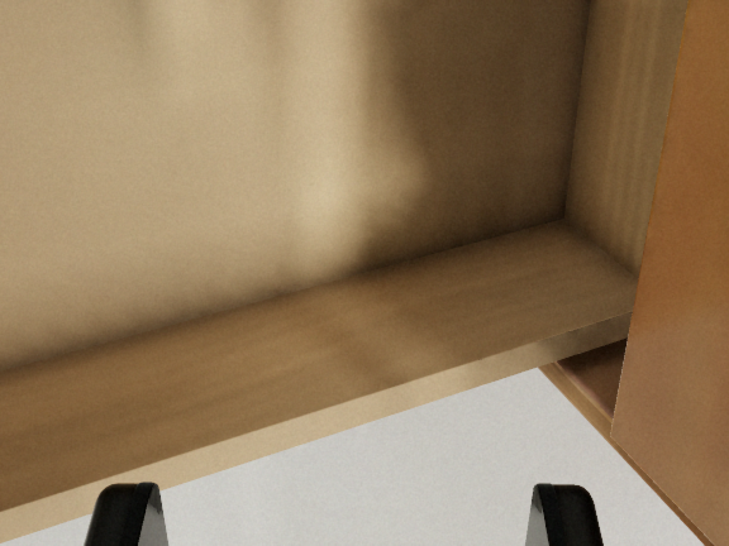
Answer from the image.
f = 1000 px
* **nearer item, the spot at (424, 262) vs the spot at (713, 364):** the spot at (713, 364)
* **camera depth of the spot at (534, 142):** 40 cm
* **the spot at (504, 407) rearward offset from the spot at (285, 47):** 25 cm
